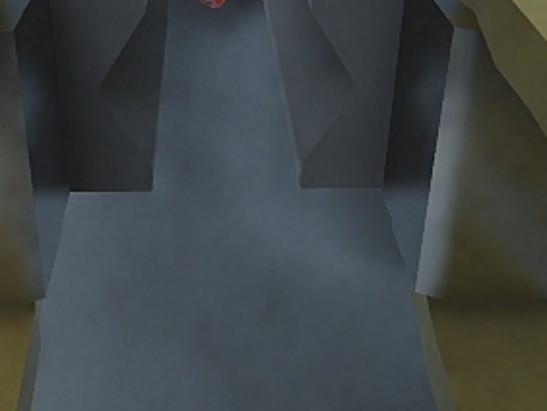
The depth at pixel <452, 303> is 6.5 cm.
The depth at pixel <388, 313> is 13.7 cm.
The depth at pixel <138, 28> is 8.9 cm.
The depth at pixel <160, 344> is 13.7 cm.
The depth at pixel <216, 142> is 14.1 cm.
The depth at pixel <105, 173> is 7.2 cm.
